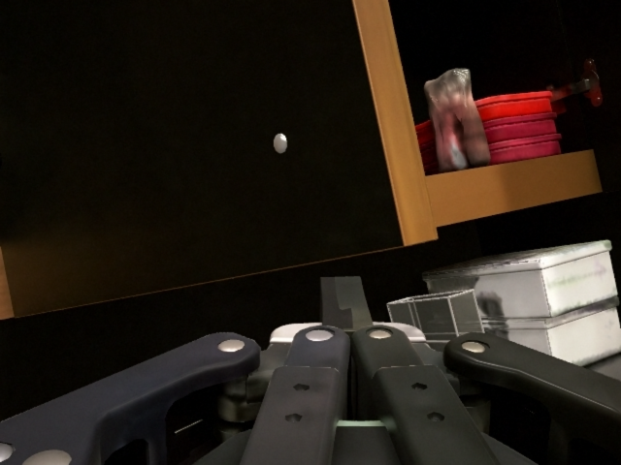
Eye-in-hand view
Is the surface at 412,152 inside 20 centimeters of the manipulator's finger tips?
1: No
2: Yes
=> 2
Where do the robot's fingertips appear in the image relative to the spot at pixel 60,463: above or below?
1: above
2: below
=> 1
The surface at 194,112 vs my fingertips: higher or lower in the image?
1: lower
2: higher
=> 2
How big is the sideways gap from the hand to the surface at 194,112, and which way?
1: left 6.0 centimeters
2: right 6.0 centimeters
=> 1
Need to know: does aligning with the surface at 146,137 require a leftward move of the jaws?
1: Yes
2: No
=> 1
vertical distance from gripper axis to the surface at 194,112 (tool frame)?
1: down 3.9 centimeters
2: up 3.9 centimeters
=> 2
